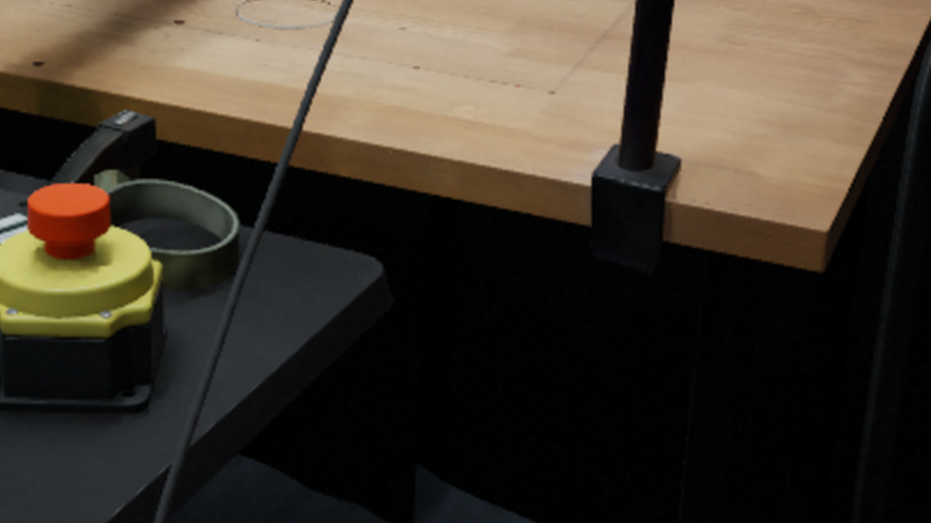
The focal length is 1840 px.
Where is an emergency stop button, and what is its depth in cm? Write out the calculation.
Location: (51, 340)
Edges: (67, 412), (78, 183)
Size in pixels = √((78 − 67)² + (412 − 183)²) = 229 px
True size ≈ 10.9 cm
Depth = focal length × true size / size in pixels = 1840 × 10.9 / 229 = 87.6 cm
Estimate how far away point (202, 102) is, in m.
1.23
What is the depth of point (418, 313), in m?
2.16
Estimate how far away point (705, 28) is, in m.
1.43
